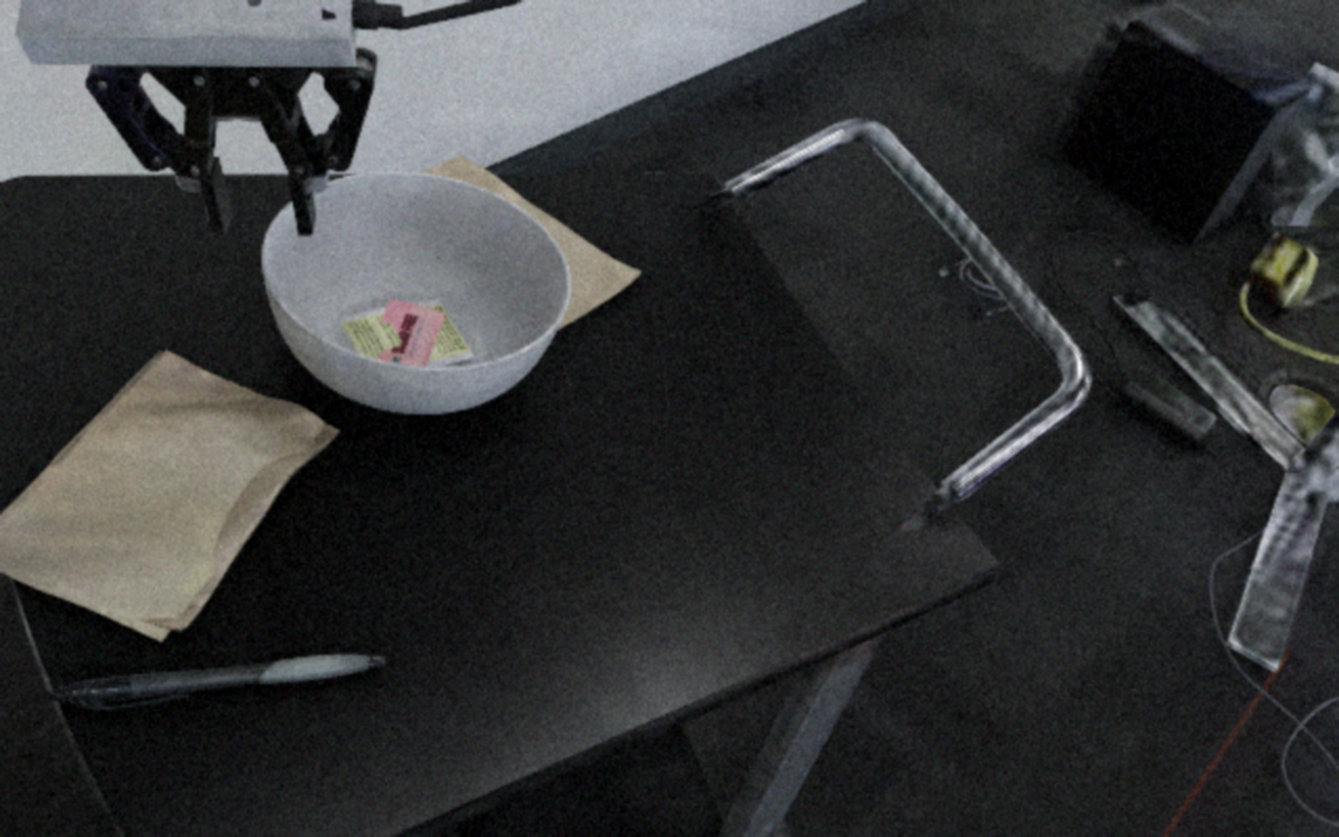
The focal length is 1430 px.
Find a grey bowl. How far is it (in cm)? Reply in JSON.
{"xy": [354, 224], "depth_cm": 85.4}
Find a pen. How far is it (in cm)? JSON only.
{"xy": [216, 676], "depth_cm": 65.0}
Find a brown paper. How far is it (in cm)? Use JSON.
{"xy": [114, 507], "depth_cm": 71.0}
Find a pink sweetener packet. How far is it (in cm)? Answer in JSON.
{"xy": [417, 344], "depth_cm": 83.0}
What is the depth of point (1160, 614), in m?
2.226
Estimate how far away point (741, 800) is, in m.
1.004
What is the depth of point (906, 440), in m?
2.368
